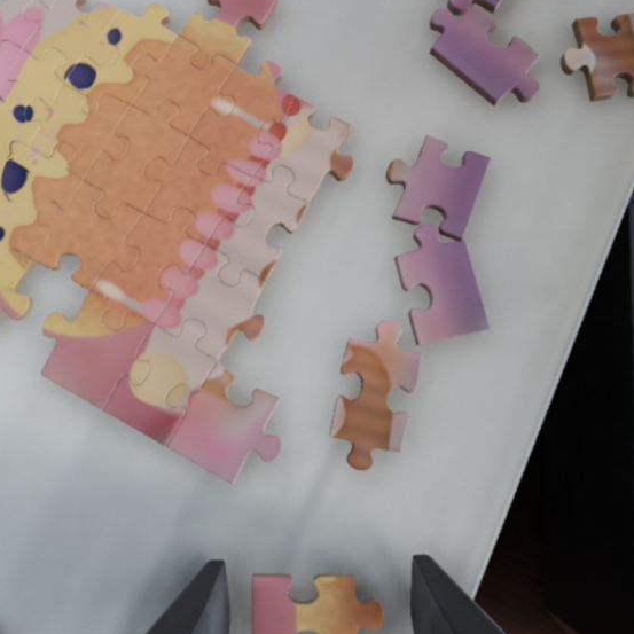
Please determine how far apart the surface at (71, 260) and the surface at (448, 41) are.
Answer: 0.099 metres
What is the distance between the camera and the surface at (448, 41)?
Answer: 0.127 metres
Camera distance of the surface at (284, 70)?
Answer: 0.128 metres
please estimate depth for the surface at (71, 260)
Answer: 0.117 metres
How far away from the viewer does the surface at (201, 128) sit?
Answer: 0.121 metres
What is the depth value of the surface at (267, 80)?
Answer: 0.124 metres
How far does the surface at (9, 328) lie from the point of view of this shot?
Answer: 0.114 metres
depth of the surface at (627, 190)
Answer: 0.124 metres
